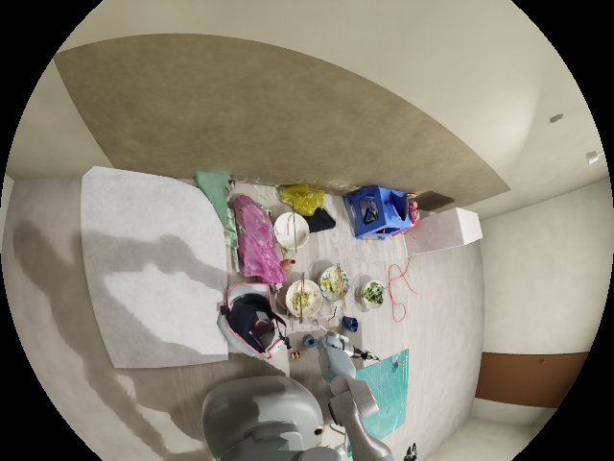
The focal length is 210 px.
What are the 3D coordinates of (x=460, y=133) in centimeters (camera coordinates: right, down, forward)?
(63.0, -39.8, 64.2)

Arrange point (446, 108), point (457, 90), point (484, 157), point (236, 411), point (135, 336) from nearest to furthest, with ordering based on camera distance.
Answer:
point (457, 90)
point (446, 108)
point (236, 411)
point (135, 336)
point (484, 157)

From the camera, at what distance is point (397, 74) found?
0.432 m

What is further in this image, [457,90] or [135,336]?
[135,336]

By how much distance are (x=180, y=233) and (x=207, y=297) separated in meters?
0.327

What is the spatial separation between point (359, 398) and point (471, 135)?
3.334 ft

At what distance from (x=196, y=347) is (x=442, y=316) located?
196.0 cm

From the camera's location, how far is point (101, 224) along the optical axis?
2.316 feet

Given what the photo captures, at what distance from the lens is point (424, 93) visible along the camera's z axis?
0.486 m

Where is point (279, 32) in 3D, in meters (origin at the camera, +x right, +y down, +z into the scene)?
(-0.060, -0.436, 0.319)

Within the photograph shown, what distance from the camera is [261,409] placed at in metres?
0.618

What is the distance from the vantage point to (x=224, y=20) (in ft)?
0.869

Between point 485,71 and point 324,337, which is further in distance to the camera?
point 324,337

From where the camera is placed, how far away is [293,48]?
369 millimetres

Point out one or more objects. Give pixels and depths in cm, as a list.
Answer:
- white bowl (317, 299): 108.4 cm
- pink plastic bag (254, 237): 93.2 cm
- blue plastic stool (388, 218): 112.6 cm

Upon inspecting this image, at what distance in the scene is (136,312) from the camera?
2.344 feet

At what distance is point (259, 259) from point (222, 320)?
0.343 metres

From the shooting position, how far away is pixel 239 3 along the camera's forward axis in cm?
23.0
